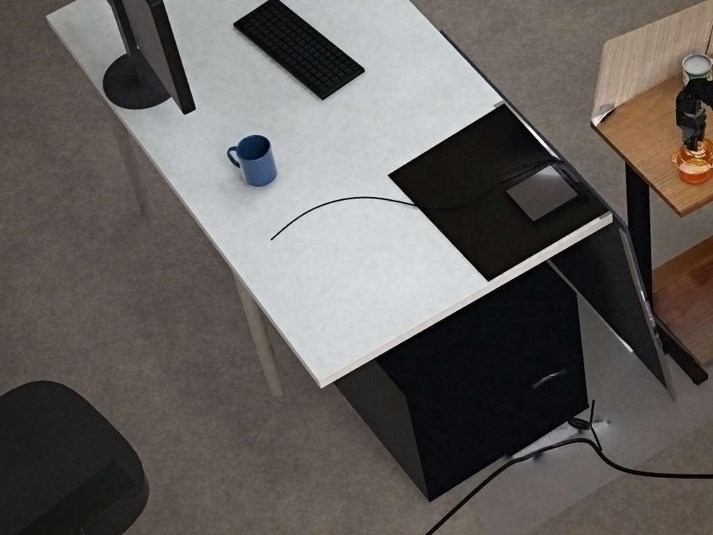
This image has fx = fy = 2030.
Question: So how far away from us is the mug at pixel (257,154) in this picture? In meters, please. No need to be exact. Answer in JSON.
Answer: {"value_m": 4.7}

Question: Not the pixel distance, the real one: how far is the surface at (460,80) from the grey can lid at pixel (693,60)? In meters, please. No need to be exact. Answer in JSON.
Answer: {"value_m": 0.5}

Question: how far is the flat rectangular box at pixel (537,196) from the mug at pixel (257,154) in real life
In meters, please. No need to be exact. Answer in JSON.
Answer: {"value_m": 0.7}

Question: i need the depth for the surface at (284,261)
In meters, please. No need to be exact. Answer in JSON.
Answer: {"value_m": 4.5}

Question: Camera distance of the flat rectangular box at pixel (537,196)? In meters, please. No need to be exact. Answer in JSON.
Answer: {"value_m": 4.5}

